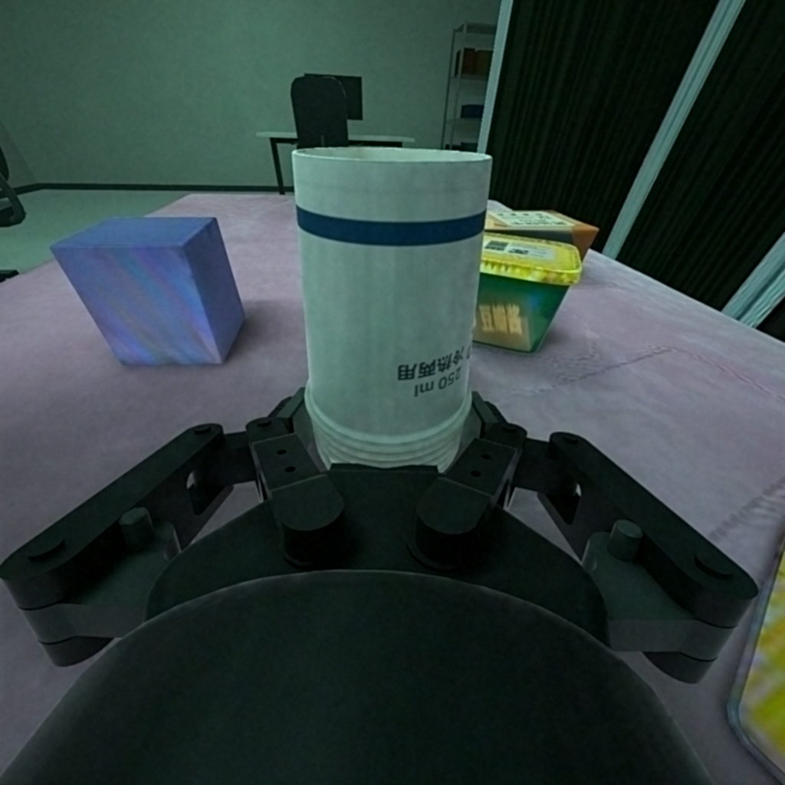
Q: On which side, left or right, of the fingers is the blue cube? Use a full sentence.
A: For alignment with the blue cube, the direction of travel is left.
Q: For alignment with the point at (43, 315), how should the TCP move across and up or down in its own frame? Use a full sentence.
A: The sideways and vertical offset from the gripper's axis to the point at (43, 315) is 29.4 centimeters left and 3.0 centimeters up.
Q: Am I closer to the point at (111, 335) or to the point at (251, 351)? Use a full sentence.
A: The fingertips lie closer to one of the point at (111, 335) and the point at (251, 351): the point at (251, 351).
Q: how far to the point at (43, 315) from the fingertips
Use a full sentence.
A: From the fingertips, the distance to the point at (43, 315) comes to 31.9 centimeters.
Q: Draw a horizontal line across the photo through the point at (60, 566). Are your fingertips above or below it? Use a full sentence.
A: The fingertips appear above the point at (60, 566) in the photo.
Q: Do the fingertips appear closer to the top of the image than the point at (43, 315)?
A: No.
